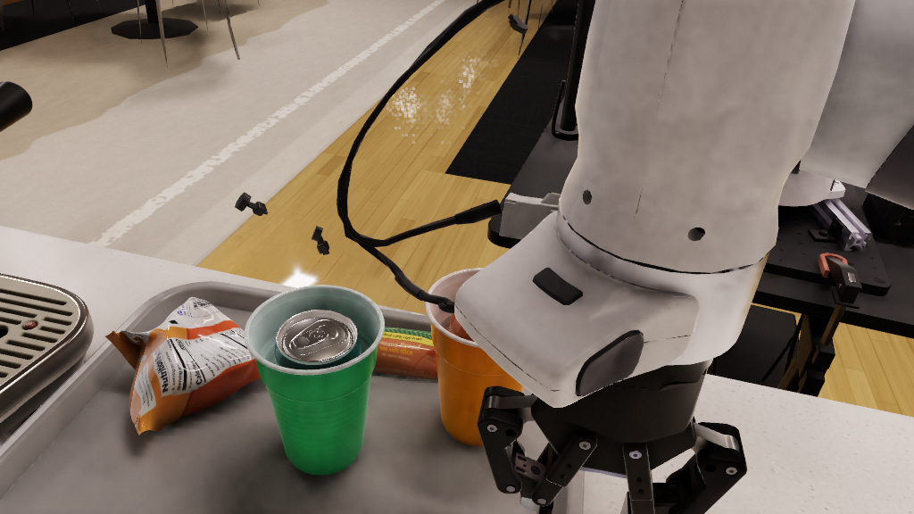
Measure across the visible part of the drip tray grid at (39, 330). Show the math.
True span ≈ 4.9 cm
Opposite edges: (7, 330), (70, 330)
Apparent span = 70 − 7 = 63 px
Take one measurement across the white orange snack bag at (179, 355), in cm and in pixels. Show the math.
True span ≈ 7.6 cm
Opposite edges: (164, 321), (202, 408)
Apparent span = √((202 − 164)² + (408 − 321)²) = 95 px
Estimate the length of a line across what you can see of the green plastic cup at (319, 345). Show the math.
True span ≈ 13.0 cm
Opposite edges: (298, 287), (359, 452)
Apparent span = √((359 − 298)² + (452 − 287)²) = 176 px
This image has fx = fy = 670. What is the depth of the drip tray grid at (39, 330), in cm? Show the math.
Distance = focal length × true span ÷ apparent span = 670 × 4.9 ÷ 63 = 52.1 cm
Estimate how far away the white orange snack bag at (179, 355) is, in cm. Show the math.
Distance = focal length × true span ÷ apparent span = 670 × 7.6 ÷ 95 = 53.6 cm
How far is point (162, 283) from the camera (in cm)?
68.0
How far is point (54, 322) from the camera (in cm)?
55.5
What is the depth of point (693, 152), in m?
0.220
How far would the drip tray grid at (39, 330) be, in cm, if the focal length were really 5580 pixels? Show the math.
Distance = focal length × true span ÷ apparent span = 5580 × 4.9 ÷ 63 = 434.0 cm
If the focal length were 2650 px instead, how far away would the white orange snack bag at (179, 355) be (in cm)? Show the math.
Distance = focal length × true span ÷ apparent span = 2650 × 7.6 ÷ 95 = 212.0 cm
